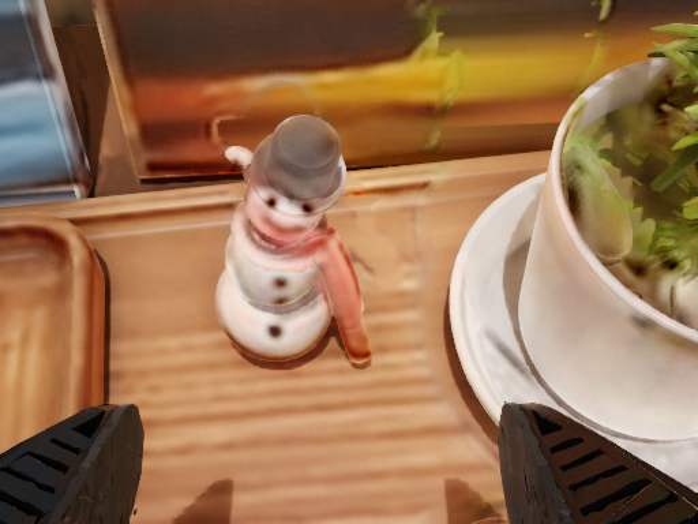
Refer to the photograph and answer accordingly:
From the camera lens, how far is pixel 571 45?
0.205 metres

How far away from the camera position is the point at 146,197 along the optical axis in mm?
213

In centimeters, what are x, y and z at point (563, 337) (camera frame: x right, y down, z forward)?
(4.5, 1.6, 15.9)

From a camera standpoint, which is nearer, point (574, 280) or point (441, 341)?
point (574, 280)

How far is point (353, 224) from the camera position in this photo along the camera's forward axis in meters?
0.217

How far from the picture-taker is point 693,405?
14.9 cm

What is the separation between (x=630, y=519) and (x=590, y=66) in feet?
0.529

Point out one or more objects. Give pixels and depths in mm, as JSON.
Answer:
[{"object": "small snowman figurine", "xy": [280, 232], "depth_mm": 152}]

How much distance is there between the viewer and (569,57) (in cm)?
20.8

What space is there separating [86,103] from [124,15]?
2.60 inches

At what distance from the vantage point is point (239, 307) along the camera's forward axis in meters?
0.175

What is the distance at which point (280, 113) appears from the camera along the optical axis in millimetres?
213

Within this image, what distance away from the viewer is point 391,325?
0.200m

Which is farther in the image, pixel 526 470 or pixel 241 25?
pixel 241 25

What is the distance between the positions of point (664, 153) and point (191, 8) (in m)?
0.118

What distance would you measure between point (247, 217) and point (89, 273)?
0.052 meters

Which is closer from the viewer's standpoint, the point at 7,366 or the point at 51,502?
the point at 51,502

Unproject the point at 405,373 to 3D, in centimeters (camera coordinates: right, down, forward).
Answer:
(1.4, 2.8, 19.3)
